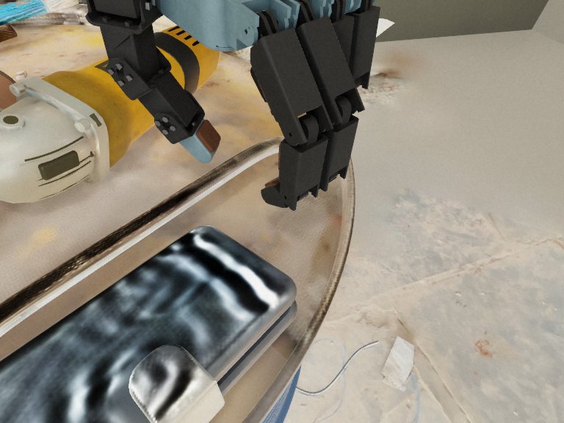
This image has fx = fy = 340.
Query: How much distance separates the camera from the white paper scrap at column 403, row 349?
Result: about 43.5 in
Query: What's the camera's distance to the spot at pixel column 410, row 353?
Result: about 43.3 in
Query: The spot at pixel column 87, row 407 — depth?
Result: about 5.7 in
